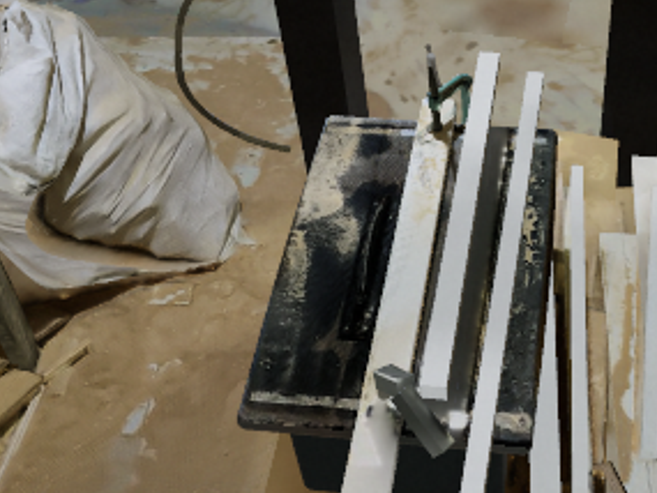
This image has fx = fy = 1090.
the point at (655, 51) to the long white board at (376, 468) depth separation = 0.6 metres
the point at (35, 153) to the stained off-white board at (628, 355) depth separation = 0.6 metres
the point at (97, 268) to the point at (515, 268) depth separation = 1.2 metres
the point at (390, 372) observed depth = 1.2 metres
